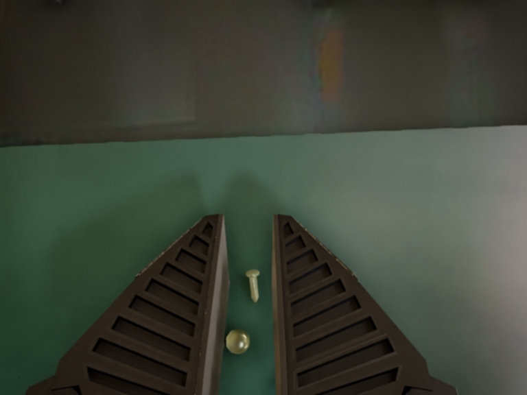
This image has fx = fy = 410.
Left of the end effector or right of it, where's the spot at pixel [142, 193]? Left.
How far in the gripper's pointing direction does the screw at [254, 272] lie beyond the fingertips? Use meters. 0.009 m.
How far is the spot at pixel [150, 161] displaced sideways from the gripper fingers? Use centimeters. Left by 3.2 cm.
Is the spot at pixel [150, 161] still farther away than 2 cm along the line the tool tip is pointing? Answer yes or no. Yes.
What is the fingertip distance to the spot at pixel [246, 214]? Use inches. 1.0 in.
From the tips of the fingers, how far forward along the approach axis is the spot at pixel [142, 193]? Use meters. 0.027 m.
